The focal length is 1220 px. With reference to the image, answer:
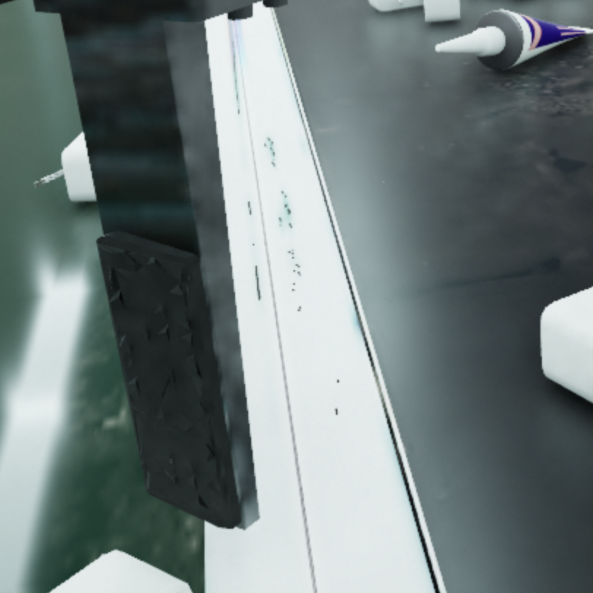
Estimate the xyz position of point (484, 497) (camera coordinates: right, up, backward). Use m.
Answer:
(0.039, -0.041, -0.252)

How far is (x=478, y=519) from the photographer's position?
246 millimetres

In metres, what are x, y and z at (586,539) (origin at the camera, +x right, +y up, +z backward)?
(0.056, -0.047, -0.236)

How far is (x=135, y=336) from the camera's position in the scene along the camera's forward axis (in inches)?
8.13

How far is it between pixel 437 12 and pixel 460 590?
45.8cm

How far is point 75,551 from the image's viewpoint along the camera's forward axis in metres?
0.25

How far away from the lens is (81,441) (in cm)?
29.2

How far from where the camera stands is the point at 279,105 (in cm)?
52.5

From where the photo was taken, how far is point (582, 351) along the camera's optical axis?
0.27m

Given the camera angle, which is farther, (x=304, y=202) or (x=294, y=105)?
(x=294, y=105)

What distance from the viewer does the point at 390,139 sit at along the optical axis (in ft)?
1.55

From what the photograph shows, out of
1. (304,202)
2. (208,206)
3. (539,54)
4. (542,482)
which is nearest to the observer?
(208,206)

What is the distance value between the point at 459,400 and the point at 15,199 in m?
0.23

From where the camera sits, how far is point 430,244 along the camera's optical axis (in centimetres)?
37.5

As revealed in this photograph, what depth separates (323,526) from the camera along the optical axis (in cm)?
24.5

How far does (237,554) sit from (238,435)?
0.04 meters

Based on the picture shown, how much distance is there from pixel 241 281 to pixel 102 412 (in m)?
0.07

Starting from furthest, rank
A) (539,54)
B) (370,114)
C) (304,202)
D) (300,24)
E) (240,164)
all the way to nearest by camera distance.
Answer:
(300,24) → (539,54) → (370,114) → (240,164) → (304,202)

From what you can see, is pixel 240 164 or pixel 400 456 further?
pixel 240 164

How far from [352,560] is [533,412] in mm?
68

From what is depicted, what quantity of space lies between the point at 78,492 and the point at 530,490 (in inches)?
3.90

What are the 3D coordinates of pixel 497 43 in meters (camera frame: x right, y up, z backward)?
(0.087, 0.110, -0.528)
